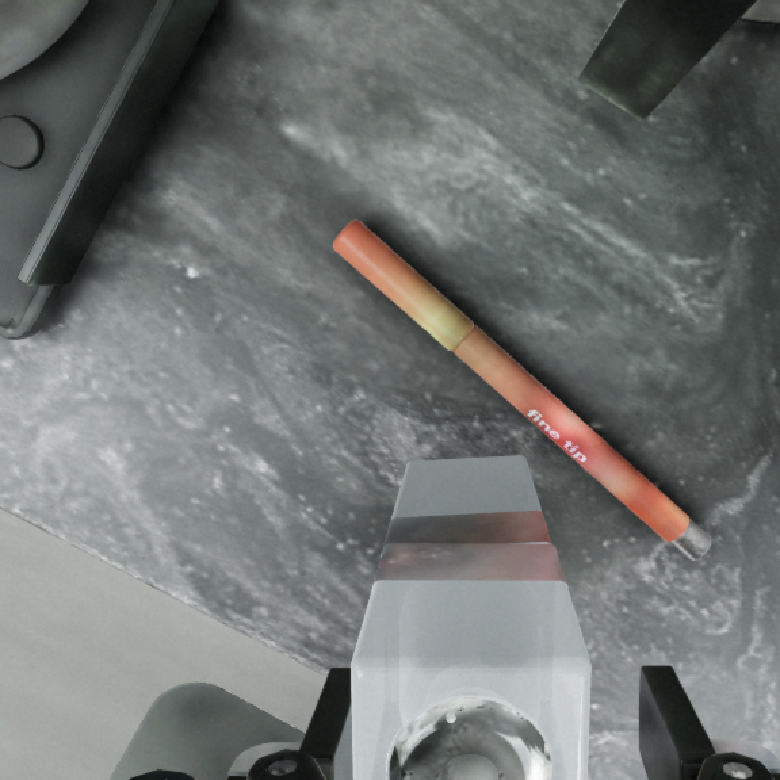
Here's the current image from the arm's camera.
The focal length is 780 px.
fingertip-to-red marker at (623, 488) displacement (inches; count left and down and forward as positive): (-1.9, -1.1, 4.0)
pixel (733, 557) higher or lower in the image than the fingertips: higher
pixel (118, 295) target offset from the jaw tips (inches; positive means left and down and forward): (5.3, -3.8, 4.3)
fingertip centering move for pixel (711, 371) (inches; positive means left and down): (-3.2, -2.7)
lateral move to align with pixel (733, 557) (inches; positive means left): -3.7
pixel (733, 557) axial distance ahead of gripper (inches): 4.6
